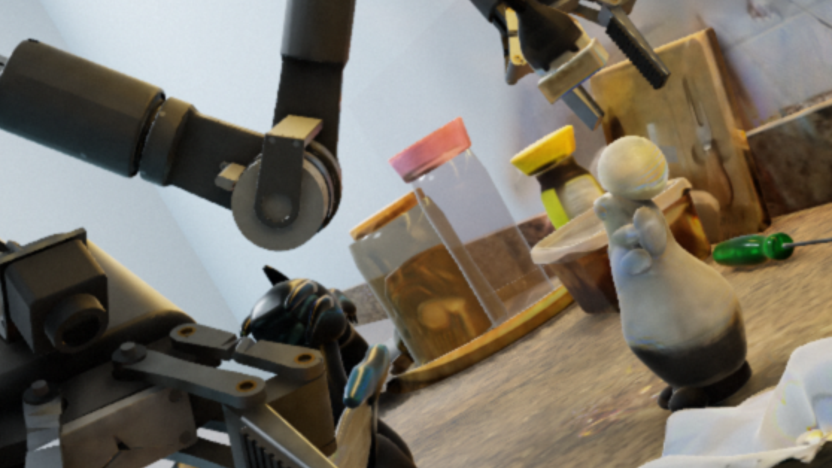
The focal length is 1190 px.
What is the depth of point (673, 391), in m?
0.658
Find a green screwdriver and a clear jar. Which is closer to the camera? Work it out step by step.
Green screwdriver: pixel (779, 249), depth ≈ 84.0 cm
Clear jar: pixel (485, 260), depth ≈ 116.4 cm
Compare the depths: 84.0 < 116.4
Answer: green screwdriver
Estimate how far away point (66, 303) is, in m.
0.329
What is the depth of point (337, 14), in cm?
99.5
